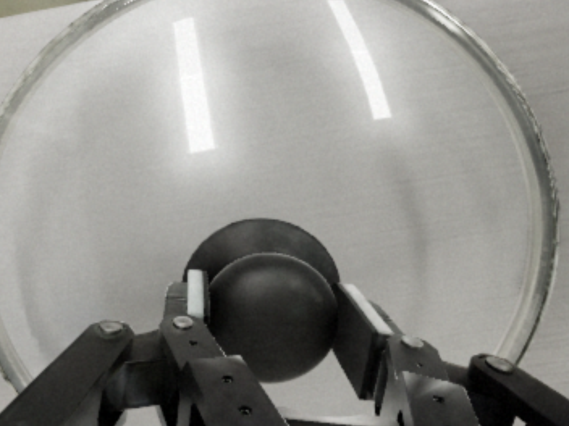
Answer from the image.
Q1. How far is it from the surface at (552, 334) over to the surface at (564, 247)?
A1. 0.050 metres

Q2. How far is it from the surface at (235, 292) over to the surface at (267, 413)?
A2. 0.062 metres

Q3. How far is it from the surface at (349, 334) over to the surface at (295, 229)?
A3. 0.039 metres

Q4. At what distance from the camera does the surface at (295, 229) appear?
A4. 0.168 metres

